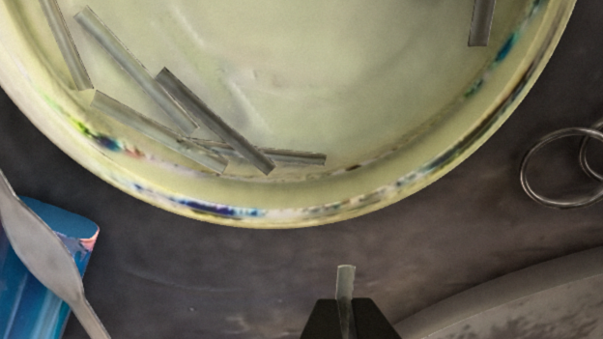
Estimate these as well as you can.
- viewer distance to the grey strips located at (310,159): 11.2 cm
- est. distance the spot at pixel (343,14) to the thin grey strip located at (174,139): 4.6 cm
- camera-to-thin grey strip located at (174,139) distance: 10.9 cm
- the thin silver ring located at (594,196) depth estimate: 11.6 cm
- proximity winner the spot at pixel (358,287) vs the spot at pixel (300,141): the spot at pixel (300,141)
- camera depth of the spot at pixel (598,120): 10.9 cm
